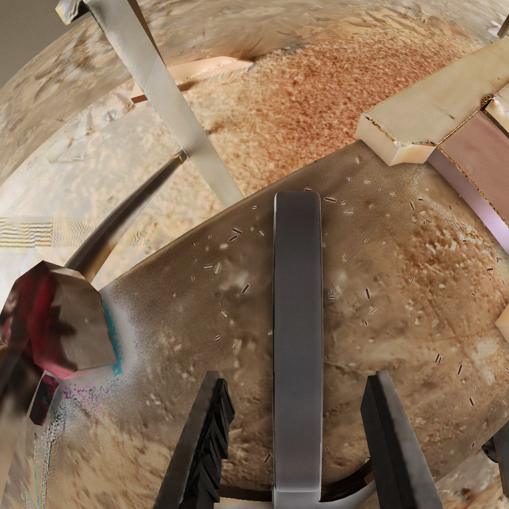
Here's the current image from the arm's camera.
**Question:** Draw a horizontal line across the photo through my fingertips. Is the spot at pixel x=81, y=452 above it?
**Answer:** No.

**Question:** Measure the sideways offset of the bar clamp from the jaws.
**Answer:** 14.4 centimeters left to line up with the bar clamp.

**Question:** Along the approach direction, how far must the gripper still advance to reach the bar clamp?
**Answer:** 4.5 centimeters in the pointing direction.

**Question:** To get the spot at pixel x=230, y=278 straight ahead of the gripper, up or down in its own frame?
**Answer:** For pointing at the spot at pixel x=230, y=278, the required vertical shift in the gripper frame is down.

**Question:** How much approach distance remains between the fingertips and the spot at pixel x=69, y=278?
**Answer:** That'd be 7.8 centimeters.

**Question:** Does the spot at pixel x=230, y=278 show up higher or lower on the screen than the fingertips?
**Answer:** In the image, the spot at pixel x=230, y=278 appears higher than the fingertips.

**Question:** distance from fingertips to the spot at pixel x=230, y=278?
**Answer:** It's 12.6 centimeters.

